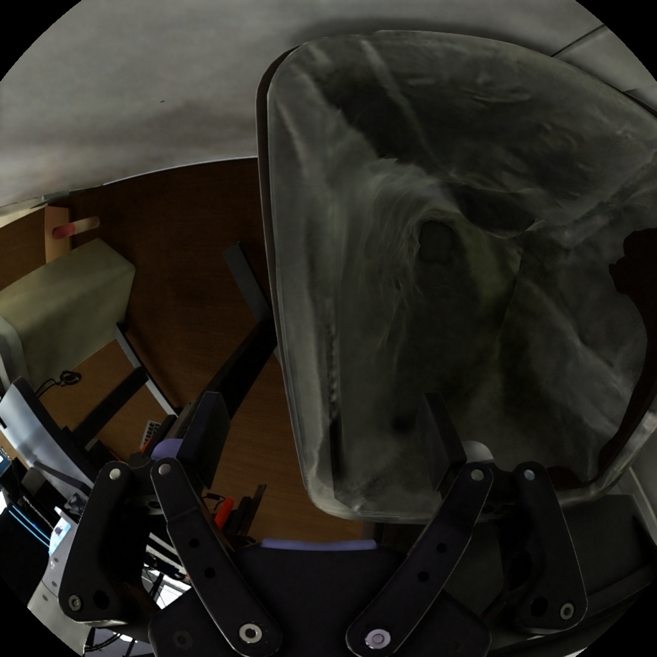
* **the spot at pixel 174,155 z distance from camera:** 544 mm.
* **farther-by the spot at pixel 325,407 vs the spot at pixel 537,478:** 121 mm.
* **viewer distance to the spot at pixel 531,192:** 198 mm.
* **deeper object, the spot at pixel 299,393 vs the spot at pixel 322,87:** The spot at pixel 299,393.
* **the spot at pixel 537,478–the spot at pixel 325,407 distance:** 140 mm.
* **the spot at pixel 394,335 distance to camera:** 380 mm.
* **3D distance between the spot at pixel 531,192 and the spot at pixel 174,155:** 739 mm.
